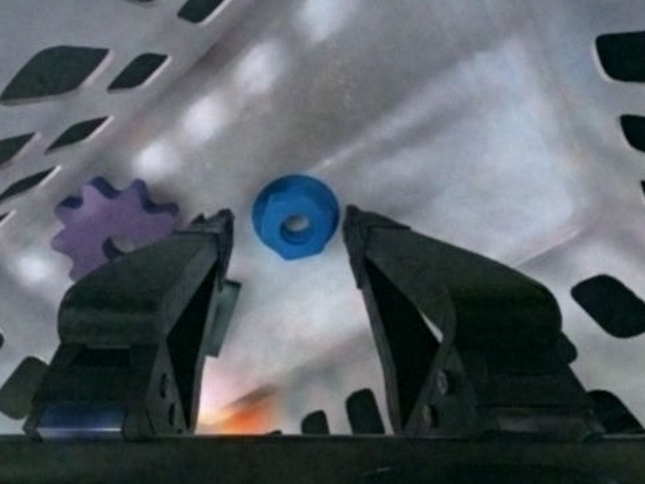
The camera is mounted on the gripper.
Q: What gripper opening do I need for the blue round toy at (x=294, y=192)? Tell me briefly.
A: A grasp on the blue round toy at (x=294, y=192) requires a jaw opening of about 31mm.
